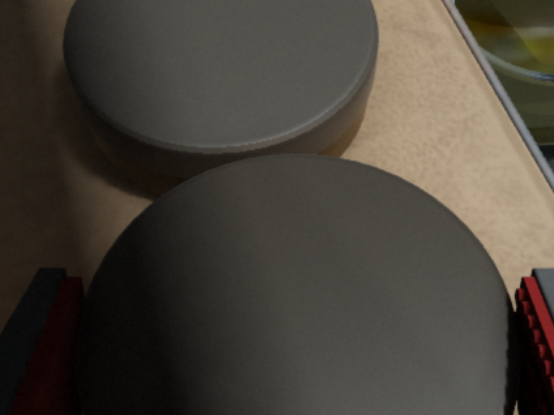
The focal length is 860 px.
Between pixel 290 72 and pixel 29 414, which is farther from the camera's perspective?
pixel 290 72

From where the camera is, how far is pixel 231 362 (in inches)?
5.79

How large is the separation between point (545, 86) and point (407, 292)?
68.6 cm

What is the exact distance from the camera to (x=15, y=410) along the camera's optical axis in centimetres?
12.4

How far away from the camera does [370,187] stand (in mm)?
167

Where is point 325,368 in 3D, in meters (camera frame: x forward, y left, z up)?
(0.146, -0.008, -0.028)

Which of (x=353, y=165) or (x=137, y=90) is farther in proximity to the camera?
(x=137, y=90)

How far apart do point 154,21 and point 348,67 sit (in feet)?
0.164

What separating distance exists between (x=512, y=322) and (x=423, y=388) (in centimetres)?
2.1

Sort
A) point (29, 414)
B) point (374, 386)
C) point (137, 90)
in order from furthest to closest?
point (137, 90) > point (374, 386) > point (29, 414)

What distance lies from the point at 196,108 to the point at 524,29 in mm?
756

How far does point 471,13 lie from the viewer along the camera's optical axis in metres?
0.908

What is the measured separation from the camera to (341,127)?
8.15 inches

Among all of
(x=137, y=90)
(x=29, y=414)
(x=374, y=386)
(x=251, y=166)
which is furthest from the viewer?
(x=137, y=90)

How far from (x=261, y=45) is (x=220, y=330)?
87 millimetres

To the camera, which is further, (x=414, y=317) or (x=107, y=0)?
(x=107, y=0)

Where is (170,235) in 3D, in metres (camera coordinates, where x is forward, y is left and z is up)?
(0.161, 0.020, -0.005)

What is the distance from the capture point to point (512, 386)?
5.69 inches

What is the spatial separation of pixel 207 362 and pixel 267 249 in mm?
25

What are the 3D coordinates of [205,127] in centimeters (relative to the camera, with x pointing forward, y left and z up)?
(19.7, 1.6, 1.8)

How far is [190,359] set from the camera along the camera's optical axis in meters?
0.147

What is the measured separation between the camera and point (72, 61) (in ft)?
0.687

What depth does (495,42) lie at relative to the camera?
2.901ft
